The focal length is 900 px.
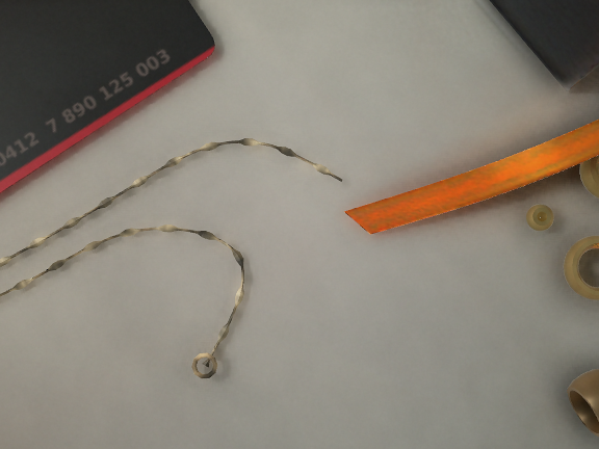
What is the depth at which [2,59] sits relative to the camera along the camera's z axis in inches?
8.25

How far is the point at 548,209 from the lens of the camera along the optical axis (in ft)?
0.661

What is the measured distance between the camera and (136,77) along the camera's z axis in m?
0.208

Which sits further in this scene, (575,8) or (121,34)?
(121,34)

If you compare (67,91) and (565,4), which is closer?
(565,4)

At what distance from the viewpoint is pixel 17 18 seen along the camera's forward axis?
8.29 inches

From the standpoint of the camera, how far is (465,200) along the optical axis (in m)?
0.201

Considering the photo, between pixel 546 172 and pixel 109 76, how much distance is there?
0.101 metres

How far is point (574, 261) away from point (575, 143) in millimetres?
26

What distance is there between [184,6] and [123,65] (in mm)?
20

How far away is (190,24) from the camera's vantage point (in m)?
0.210

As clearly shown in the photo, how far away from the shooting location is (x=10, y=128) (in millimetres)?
208

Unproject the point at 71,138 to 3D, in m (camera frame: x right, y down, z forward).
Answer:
(-0.053, -0.020, 0.207)

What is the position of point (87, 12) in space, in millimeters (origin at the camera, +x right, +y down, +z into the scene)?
(-50, -50, 210)

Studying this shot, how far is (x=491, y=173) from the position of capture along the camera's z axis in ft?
0.656

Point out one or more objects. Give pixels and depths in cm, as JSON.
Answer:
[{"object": "orange ribbon", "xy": [422, 200], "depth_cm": 20.3}, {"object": "long thin beaded string", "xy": [129, 232], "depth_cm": 20.5}]
